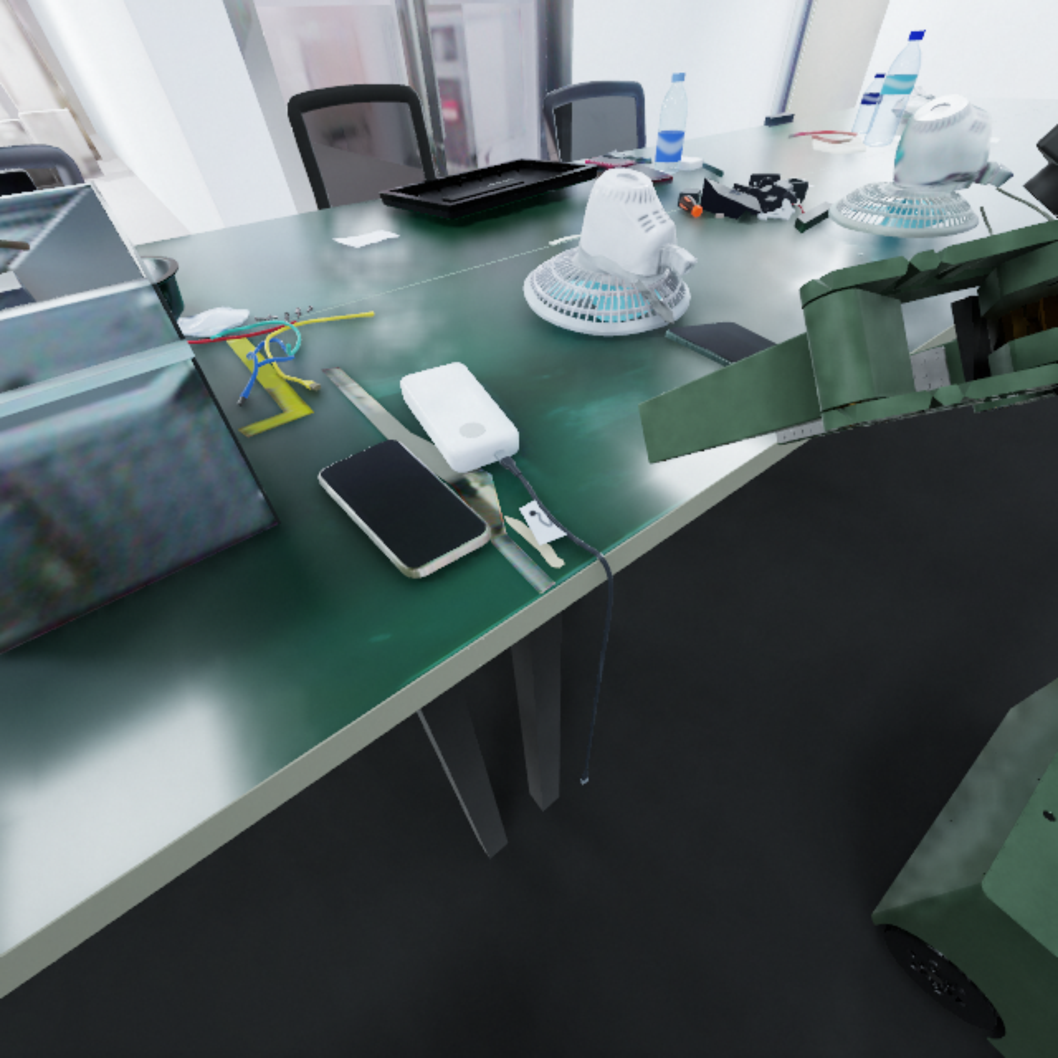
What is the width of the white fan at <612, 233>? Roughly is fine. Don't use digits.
sixteen centimetres
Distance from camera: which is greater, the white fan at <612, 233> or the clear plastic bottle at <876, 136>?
the clear plastic bottle
